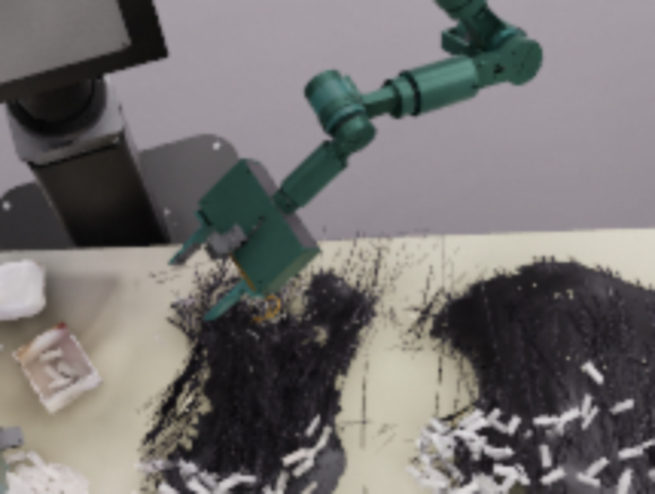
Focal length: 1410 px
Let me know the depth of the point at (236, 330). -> approximately 2.1 m
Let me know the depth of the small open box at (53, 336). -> approximately 2.1 m
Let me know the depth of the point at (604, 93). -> approximately 3.1 m
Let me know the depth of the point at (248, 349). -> approximately 2.1 m
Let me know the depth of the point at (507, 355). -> approximately 2.0 m
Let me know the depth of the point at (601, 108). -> approximately 3.1 m
